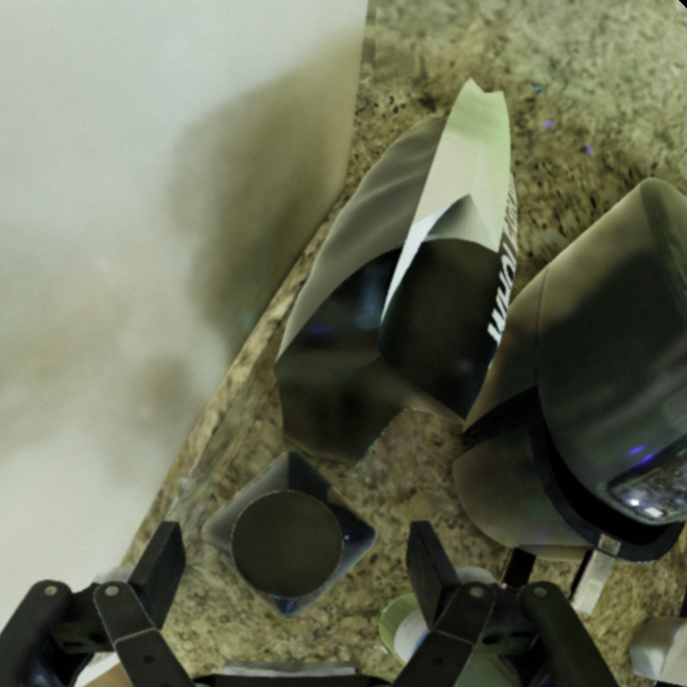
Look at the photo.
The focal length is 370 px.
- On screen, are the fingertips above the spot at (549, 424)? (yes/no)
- No.
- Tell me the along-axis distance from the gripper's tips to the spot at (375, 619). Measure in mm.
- Approximately 153mm.
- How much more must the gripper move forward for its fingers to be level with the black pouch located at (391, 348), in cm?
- I'd say 1.7cm.
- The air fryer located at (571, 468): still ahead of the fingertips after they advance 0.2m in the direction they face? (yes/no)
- no
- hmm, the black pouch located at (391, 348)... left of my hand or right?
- Going by the photo, right.
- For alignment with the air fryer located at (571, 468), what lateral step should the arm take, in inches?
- Looks like 8.4in right.
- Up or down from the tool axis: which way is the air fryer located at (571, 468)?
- The gripper should go down.
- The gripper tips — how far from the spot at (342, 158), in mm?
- I estimate 383mm.
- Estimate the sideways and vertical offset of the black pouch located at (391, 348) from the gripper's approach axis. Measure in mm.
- Go 38mm right and 70mm up.
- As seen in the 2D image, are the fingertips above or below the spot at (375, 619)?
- In the 2D image, the fingertips are above the spot at (375, 619).
